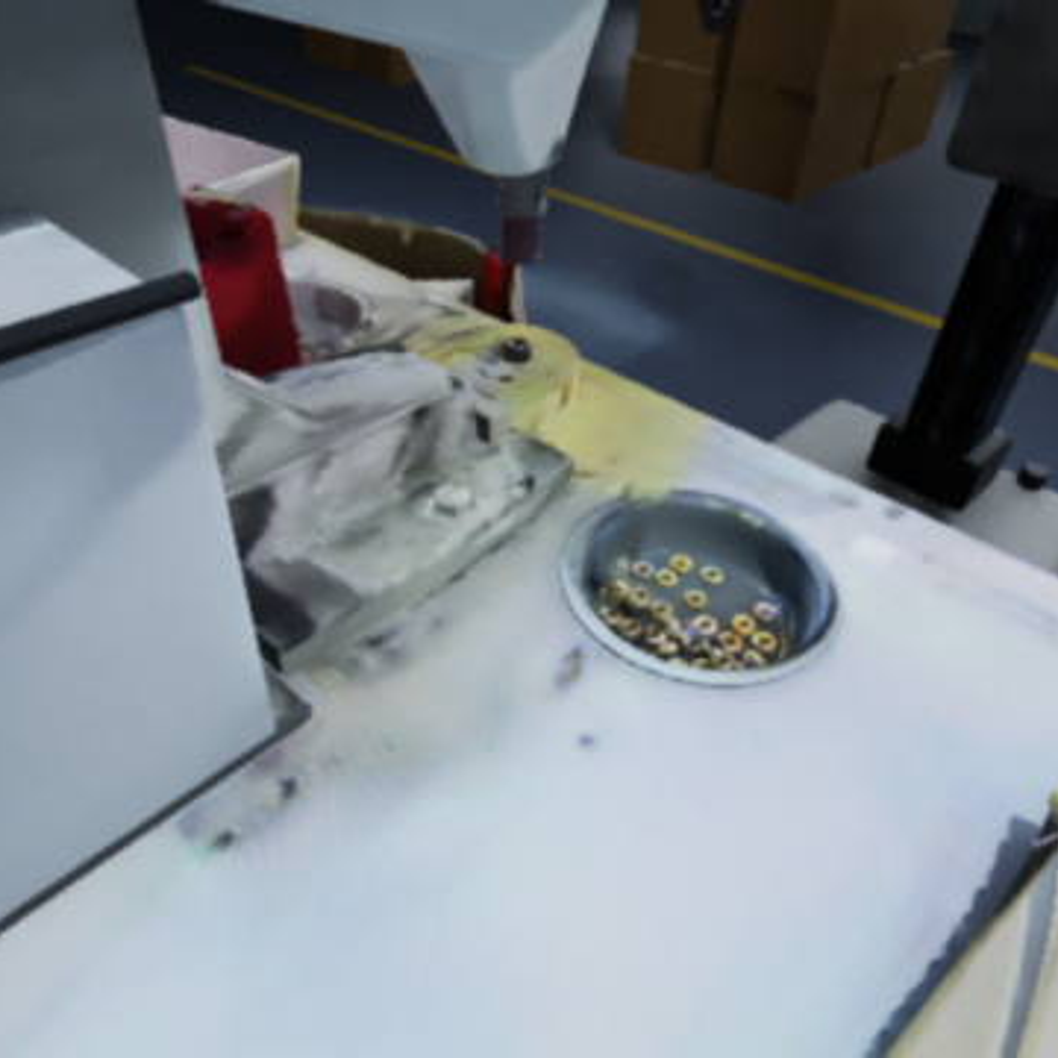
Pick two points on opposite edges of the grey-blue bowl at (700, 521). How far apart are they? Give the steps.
Actual size ≈ 11.7 cm
Edge pixels: (562, 557), (837, 625)
Size in the image = sqrt((837 - 562)^2 + (625 - 557)^2) = 283 px
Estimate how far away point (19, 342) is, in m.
0.17
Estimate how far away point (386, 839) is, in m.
0.28
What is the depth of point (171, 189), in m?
0.27
